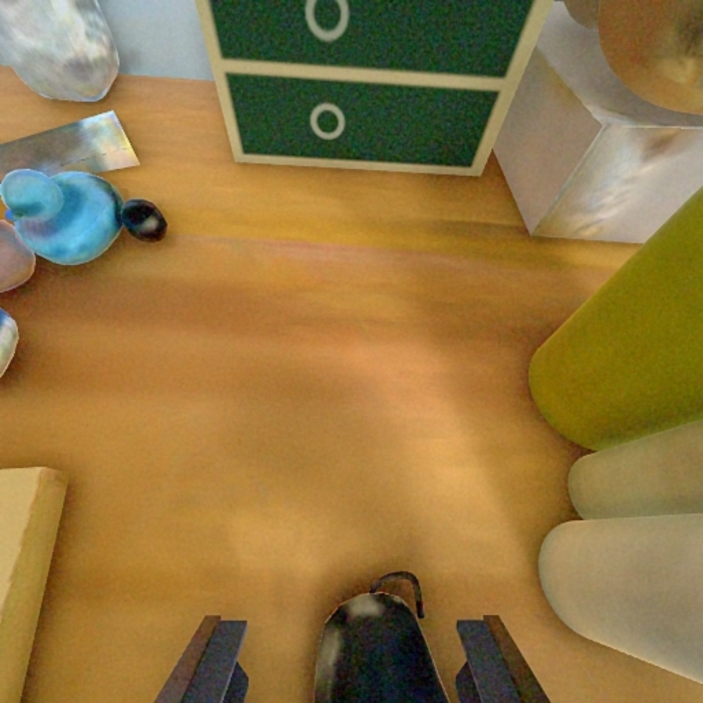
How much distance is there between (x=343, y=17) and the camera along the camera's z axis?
16.9 cm

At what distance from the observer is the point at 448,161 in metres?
0.231

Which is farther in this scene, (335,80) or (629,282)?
(335,80)

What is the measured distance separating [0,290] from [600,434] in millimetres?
277

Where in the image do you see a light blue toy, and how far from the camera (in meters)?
(37, 205), 0.165 meters

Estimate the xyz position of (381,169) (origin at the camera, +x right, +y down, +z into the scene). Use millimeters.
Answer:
(19, -116, 237)

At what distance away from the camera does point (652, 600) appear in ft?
0.299

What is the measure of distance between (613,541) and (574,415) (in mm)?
53

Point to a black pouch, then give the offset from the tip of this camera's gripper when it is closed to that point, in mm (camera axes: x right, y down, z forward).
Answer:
(356, 665), offset (1, 13, 5)

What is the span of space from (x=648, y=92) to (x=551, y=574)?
18.8cm

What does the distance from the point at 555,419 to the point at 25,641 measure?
0.209 m

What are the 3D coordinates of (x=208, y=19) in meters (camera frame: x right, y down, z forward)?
(-0.065, -0.151, 0.170)

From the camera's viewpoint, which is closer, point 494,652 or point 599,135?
point 494,652

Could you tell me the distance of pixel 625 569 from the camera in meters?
0.101

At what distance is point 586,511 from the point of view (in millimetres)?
146

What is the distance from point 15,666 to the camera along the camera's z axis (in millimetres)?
117

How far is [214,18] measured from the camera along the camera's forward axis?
170 mm

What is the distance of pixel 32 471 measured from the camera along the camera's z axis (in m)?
0.133

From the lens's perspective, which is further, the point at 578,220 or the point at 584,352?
the point at 578,220
